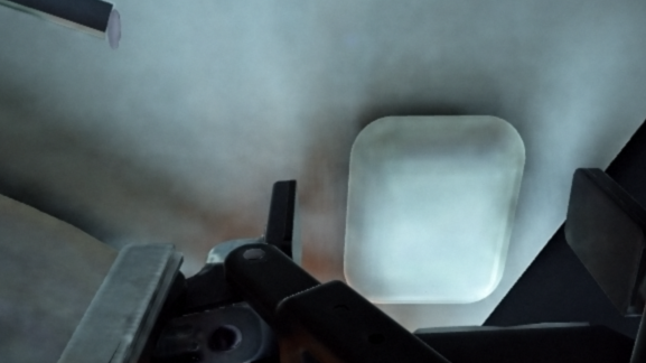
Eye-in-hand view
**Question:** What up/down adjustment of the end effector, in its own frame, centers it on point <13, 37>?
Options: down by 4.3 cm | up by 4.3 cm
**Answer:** up by 4.3 cm

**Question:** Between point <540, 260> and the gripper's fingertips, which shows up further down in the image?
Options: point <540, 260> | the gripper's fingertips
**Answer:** point <540, 260>

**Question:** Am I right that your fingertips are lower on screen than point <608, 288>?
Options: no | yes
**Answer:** no

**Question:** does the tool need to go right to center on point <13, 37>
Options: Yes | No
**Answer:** No

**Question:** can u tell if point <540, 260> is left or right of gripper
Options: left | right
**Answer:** right

